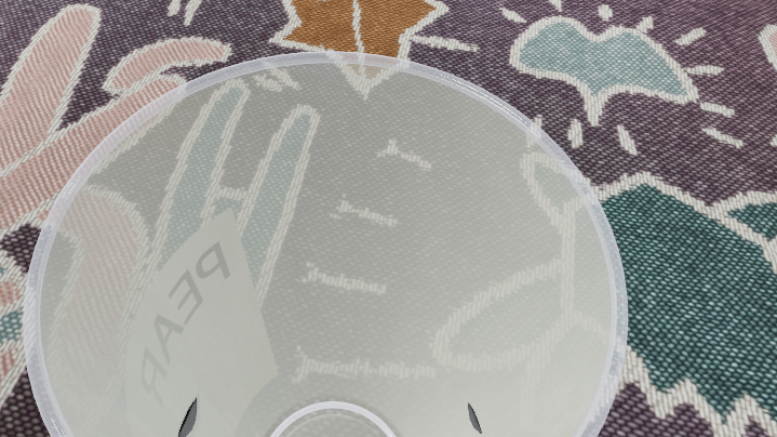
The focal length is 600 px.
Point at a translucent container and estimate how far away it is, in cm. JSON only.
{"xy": [257, 259], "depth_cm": 15.3}
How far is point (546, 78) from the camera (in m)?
0.358
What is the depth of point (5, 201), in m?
0.298
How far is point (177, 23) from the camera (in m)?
0.390
